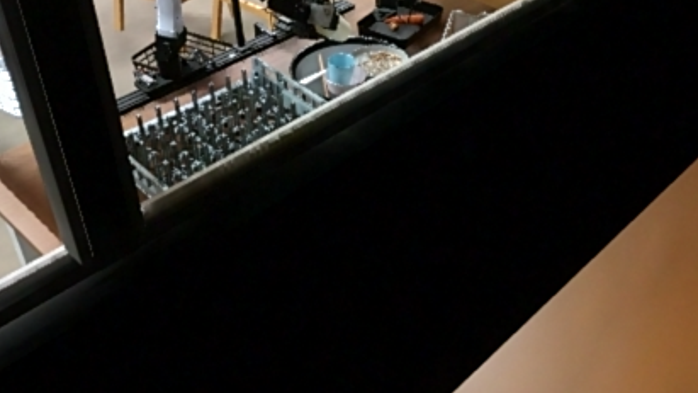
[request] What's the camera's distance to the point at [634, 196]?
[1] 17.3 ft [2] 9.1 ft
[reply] [2]
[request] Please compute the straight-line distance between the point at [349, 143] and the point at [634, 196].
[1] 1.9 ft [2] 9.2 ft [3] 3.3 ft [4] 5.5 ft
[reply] [4]
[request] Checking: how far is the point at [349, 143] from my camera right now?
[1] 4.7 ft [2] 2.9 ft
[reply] [1]
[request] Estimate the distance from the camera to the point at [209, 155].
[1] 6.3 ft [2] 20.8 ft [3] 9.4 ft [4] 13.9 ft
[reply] [1]
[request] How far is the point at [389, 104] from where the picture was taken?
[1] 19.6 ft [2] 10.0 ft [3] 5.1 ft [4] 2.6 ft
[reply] [3]
